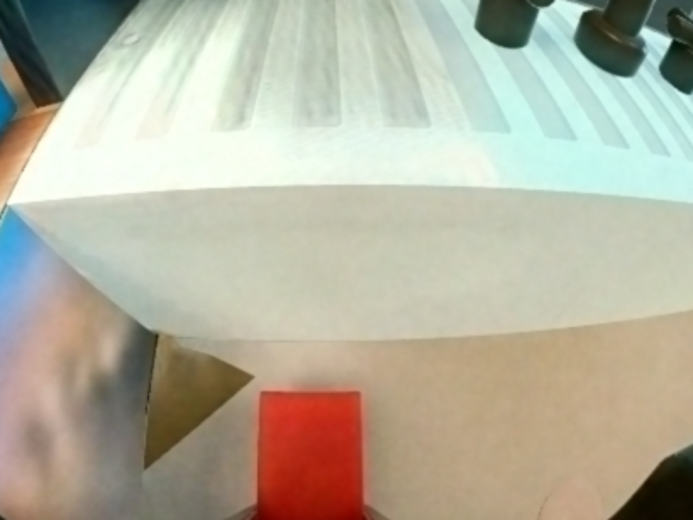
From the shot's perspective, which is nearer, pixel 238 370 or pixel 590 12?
pixel 590 12

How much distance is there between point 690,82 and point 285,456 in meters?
0.190

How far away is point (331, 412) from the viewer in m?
0.103

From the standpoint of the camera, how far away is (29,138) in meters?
0.070

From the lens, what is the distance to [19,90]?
8.3cm

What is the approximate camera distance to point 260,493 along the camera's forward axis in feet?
0.292

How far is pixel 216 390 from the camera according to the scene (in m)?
0.131

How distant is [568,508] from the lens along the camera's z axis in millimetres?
109

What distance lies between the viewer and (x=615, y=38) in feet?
0.263

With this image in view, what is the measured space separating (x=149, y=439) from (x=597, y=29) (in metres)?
0.211

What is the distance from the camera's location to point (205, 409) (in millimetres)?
128

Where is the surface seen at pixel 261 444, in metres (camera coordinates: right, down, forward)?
(-0.023, 0.053, 0.096)

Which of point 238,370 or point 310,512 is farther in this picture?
point 238,370

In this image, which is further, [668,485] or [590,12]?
[590,12]

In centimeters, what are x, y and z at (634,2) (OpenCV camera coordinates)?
(8.7, -7.5, 7.0)

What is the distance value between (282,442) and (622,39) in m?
0.158
